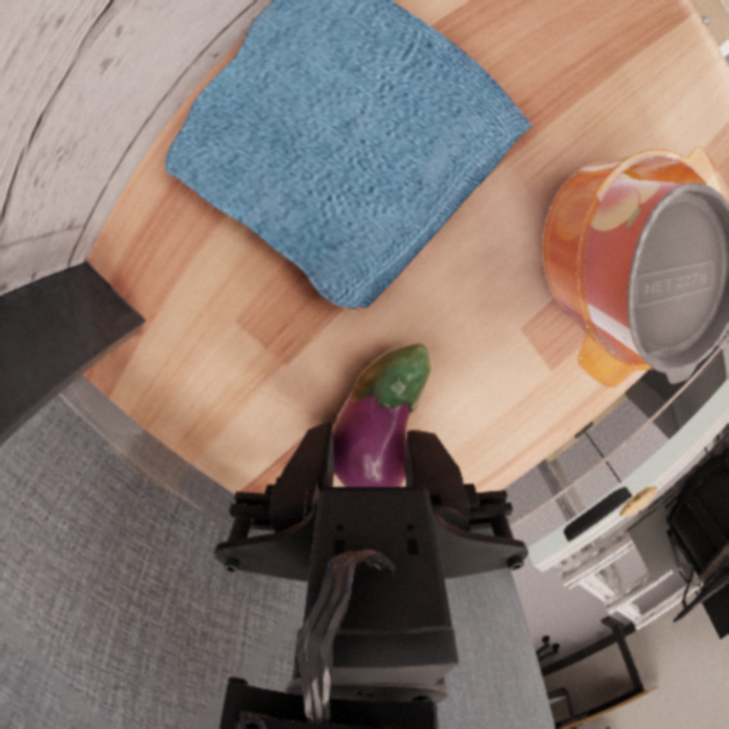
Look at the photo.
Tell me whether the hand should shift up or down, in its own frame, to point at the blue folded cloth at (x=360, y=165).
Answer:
up
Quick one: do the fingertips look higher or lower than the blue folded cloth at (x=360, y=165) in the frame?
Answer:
lower
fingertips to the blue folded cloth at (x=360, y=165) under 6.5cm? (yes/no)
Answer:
no
